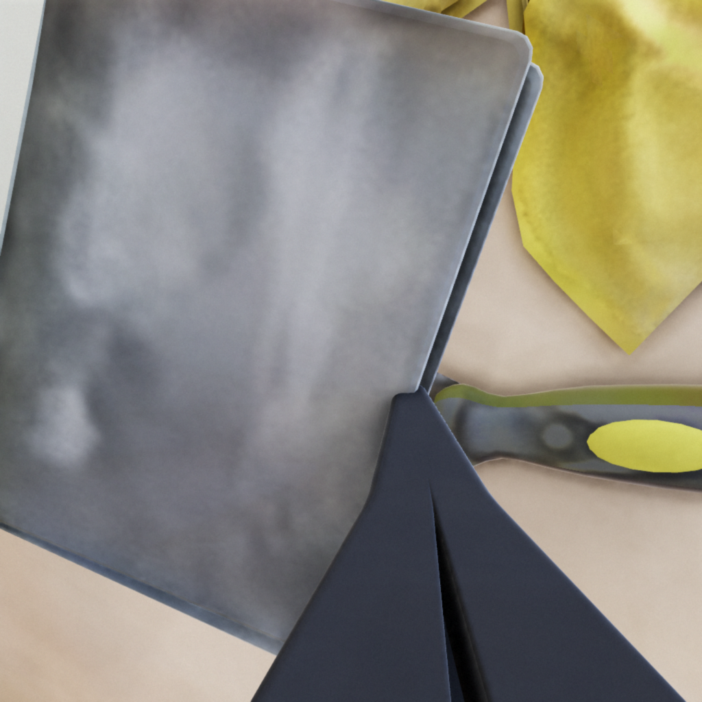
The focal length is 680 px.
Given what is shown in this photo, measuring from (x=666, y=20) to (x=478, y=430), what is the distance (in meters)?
0.119

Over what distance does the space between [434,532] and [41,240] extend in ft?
0.271

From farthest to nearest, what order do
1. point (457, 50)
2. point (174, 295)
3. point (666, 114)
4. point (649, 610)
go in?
1. point (649, 610)
2. point (666, 114)
3. point (174, 295)
4. point (457, 50)

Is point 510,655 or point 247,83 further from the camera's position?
point 247,83

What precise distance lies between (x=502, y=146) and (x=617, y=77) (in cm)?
9.4

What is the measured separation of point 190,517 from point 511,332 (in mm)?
123

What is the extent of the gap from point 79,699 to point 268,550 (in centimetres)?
22.7

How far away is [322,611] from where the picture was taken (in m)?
0.066

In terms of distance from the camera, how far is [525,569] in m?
0.071

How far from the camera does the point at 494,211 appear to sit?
10.5cm

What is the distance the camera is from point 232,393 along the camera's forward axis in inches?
4.61

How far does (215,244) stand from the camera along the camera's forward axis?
110 millimetres

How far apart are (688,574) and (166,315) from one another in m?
0.189

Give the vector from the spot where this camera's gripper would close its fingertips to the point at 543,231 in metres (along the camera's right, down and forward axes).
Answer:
(0.046, -0.045, 0.079)

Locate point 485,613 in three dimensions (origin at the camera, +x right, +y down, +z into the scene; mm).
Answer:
(13, 25, 66)

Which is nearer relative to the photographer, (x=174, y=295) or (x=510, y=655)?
(x=510, y=655)

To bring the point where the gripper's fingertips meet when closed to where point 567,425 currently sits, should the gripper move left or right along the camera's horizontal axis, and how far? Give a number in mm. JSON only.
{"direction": "right", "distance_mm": 53}

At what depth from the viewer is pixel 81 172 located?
0.366 ft

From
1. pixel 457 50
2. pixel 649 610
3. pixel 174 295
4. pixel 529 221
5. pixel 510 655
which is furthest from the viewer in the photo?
pixel 649 610

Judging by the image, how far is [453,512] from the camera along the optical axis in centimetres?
8.0

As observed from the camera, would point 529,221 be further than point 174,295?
Yes

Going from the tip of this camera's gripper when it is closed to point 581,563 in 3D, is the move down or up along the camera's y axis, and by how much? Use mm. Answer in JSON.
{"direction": "down", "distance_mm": 60}

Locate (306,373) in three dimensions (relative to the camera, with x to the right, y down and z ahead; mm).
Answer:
(-7, 4, 113)

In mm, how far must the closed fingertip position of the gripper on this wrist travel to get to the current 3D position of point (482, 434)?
96

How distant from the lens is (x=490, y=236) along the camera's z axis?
8.13 inches

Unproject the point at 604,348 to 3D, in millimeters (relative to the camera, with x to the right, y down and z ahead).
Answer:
(77, -1, 207)

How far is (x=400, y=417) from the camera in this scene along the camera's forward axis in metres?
0.103
